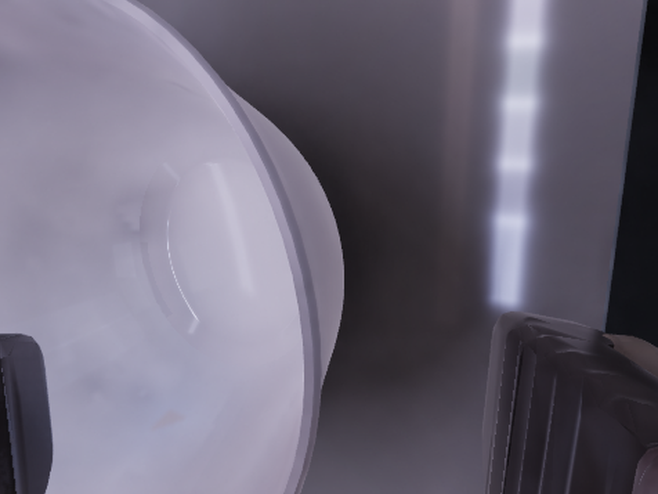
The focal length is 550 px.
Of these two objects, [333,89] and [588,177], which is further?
[333,89]

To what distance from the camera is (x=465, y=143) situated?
13.3cm

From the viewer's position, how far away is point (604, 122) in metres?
0.12

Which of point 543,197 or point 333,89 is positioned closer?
point 543,197

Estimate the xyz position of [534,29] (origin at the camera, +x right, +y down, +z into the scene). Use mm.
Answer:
(44, -47, 120)

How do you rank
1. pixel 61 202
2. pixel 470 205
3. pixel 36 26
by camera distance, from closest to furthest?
1. pixel 36 26
2. pixel 470 205
3. pixel 61 202

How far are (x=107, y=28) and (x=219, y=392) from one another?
0.10 meters

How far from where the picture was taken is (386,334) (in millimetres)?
153

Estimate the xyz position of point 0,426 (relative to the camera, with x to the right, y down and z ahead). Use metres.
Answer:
(-0.038, 0.021, 0.065)

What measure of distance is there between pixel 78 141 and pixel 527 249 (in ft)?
0.39

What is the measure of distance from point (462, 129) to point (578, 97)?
0.03 m

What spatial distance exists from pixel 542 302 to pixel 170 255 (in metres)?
0.11

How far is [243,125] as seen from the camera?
8.1 cm

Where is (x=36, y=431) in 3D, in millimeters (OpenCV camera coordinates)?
(-40, 25, 75)

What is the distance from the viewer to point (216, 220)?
6.48 inches

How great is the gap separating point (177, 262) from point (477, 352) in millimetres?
94

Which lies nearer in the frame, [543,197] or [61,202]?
[543,197]

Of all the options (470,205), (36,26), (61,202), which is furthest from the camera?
(61,202)

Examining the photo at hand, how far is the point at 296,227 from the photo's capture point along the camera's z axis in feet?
0.27

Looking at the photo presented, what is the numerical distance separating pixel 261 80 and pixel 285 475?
0.11 meters

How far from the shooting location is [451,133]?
0.439 ft

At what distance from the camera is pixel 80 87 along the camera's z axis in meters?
0.13

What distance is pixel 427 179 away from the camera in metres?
0.14
